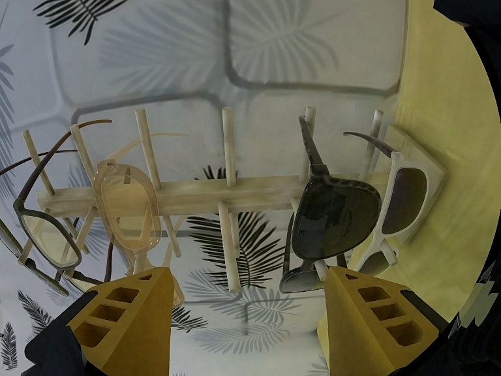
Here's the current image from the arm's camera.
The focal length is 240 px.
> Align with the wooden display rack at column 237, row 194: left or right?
Left
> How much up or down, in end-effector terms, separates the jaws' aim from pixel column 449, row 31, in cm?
Up by 13.7 centimeters
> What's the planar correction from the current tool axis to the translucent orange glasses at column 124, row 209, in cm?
Left by 7.7 centimeters; up by 0.5 centimeters
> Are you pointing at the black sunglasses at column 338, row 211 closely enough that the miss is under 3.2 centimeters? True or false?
False
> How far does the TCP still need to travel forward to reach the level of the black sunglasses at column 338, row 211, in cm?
3.8 centimeters
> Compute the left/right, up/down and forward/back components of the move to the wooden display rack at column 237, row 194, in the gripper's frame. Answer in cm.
Left by 1.0 centimeters; down by 2.2 centimeters; forward by 10.4 centimeters
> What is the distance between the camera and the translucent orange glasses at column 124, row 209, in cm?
13.2 centimeters
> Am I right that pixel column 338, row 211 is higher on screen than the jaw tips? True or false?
True
